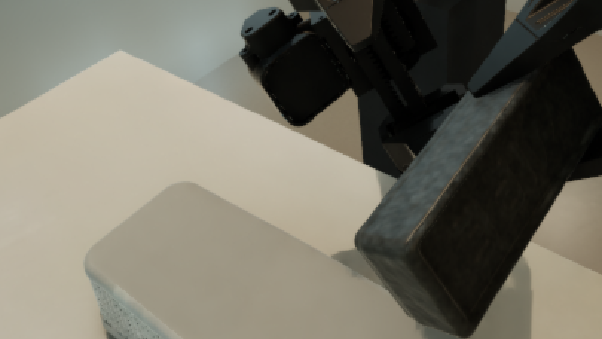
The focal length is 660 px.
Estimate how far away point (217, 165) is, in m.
0.55
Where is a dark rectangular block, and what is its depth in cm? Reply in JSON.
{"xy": [455, 246], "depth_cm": 23.8}
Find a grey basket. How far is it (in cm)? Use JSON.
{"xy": [250, 307], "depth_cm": 35.9}
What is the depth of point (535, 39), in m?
0.26
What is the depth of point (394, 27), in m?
0.39
